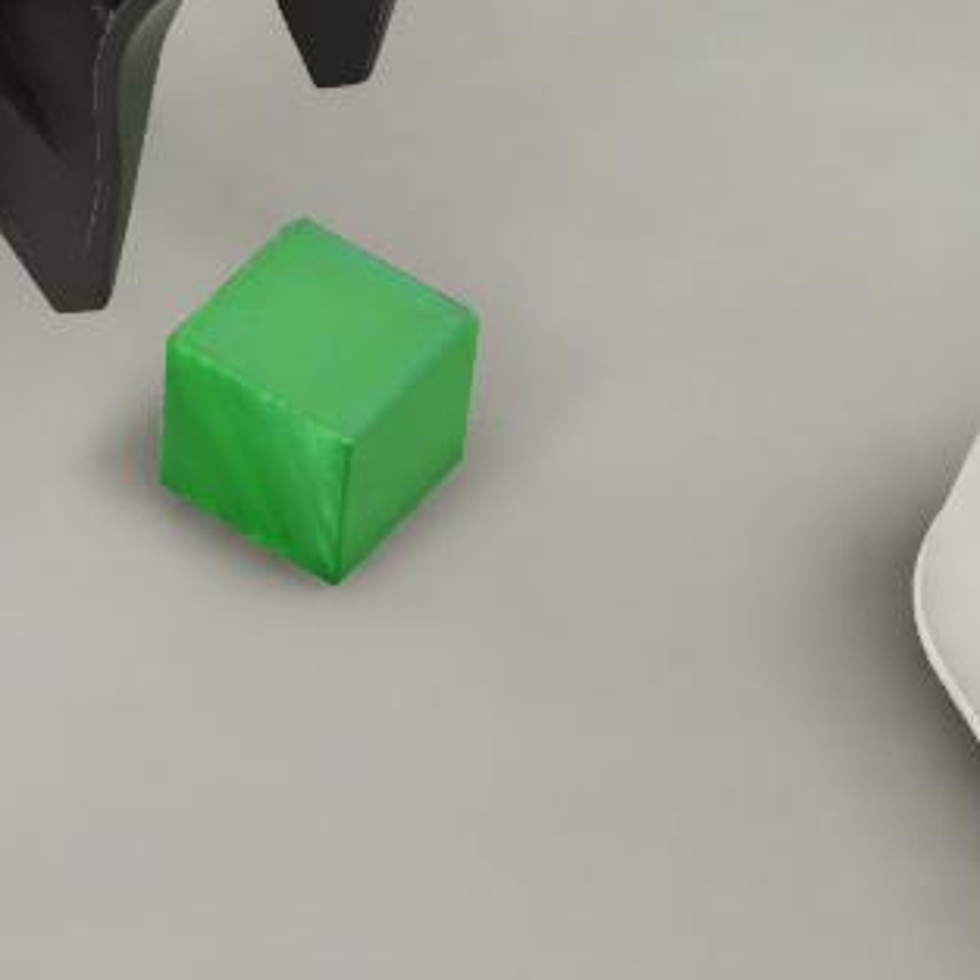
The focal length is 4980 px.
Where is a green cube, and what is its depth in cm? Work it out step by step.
Location: (311, 327)
Edges: (238, 528), (392, 266)
Apparent span = sqrt((392 - 238)^2 + (528 - 266)^2) = 304 px
Real span ≈ 5.3 cm
Depth = focal length * real span / apparent span = 4980 * 5.3 / 304 = 86.8 cm
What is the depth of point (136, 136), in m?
0.805
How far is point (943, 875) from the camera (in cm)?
82.7
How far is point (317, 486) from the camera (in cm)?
85.0
